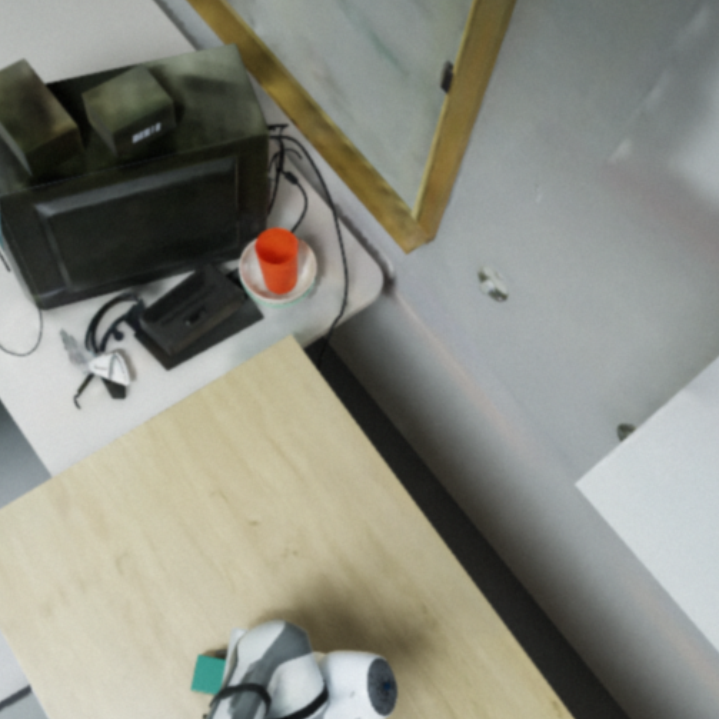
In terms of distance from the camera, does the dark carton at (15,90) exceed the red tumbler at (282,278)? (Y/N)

N

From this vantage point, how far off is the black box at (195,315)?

1.84 m

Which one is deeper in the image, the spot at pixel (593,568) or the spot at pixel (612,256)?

The spot at pixel (593,568)

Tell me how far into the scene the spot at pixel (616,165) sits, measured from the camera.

1.26 m

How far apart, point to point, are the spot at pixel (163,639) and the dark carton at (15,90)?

0.88 m

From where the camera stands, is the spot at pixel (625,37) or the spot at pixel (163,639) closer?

The spot at pixel (625,37)

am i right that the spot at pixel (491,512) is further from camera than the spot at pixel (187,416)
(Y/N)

Y

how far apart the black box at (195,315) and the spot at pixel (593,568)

0.99 m

